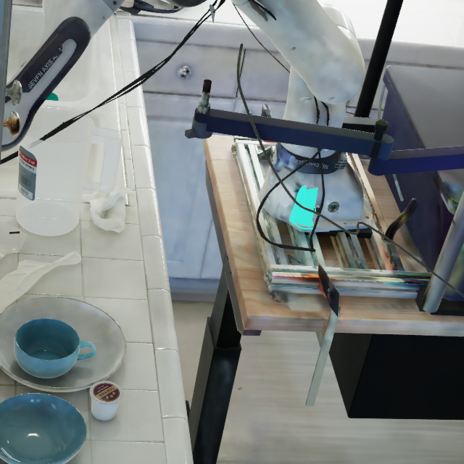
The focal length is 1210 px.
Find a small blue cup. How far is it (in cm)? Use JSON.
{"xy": [60, 353], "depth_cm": 193.2}
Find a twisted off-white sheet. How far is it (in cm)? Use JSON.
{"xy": [15, 280], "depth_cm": 207.0}
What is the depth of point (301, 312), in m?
2.167
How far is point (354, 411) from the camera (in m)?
2.508
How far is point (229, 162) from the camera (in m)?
2.537
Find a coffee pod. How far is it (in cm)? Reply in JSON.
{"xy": [106, 407], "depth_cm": 182.1}
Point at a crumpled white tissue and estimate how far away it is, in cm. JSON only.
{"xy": [106, 212], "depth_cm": 226.5}
